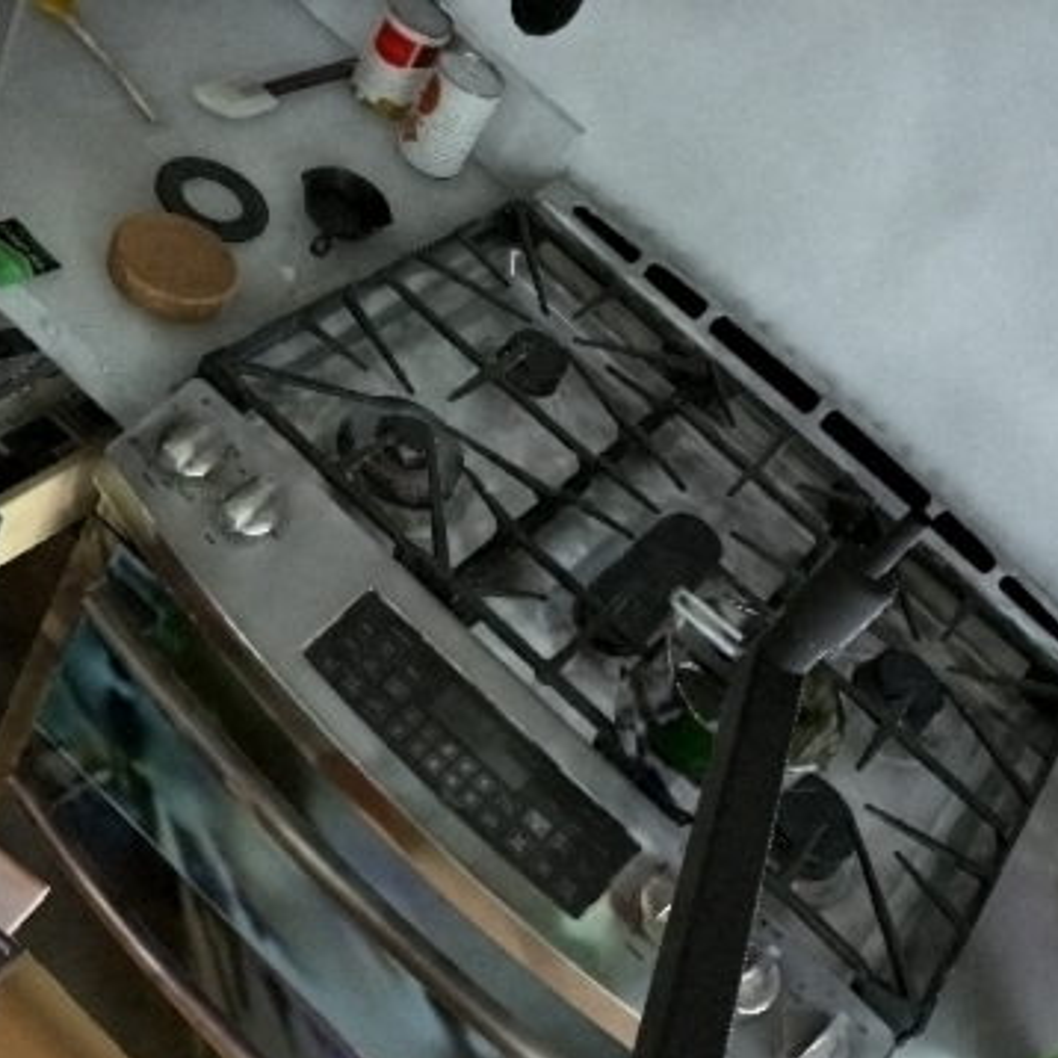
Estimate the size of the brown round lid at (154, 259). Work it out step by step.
Physical size: about 11.4 cm
Edge pixels: (112, 238), (230, 297)
Size in pixels = sqrt((230 - 112)^2 + (297 - 238)^2) = 132 px
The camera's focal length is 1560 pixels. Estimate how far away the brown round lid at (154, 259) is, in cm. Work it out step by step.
Depth = focal length * physical size / size in pixels = 1560 * 11.4 / 132 = 134.7 cm
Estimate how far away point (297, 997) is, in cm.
149.4
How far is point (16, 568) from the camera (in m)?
1.545
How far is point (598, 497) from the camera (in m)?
1.517
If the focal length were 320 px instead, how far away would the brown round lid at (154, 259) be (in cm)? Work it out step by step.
Depth = focal length * physical size / size in pixels = 320 * 11.4 / 132 = 27.6 cm
